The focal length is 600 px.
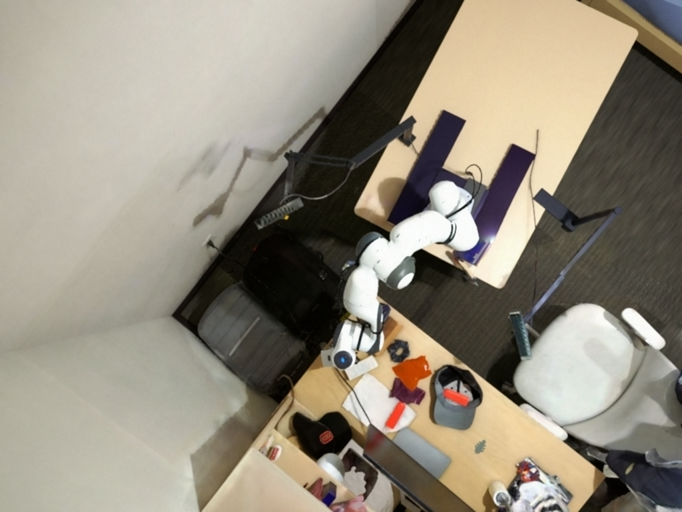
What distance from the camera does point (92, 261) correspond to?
6.227 feet

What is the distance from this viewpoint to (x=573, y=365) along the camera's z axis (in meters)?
2.724

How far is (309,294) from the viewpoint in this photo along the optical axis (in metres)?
3.048

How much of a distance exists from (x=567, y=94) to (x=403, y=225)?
107.4 cm

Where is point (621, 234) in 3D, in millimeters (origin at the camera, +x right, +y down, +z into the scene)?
(1497, -116, 3192)

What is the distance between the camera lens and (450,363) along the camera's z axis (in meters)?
2.481

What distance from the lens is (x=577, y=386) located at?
2719 mm

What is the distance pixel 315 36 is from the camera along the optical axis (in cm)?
225.3

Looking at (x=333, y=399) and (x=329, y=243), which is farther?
(x=329, y=243)

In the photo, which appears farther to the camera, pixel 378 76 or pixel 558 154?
pixel 378 76

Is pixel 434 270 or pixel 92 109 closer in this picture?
pixel 92 109

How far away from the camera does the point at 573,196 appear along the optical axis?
321.3 cm

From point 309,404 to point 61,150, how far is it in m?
1.532

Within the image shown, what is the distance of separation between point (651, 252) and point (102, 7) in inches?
116.65

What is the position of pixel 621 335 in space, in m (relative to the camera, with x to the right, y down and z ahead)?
(1.280, 0.360, 2.722)

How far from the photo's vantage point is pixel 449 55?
2496mm

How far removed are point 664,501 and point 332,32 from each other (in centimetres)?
206.9
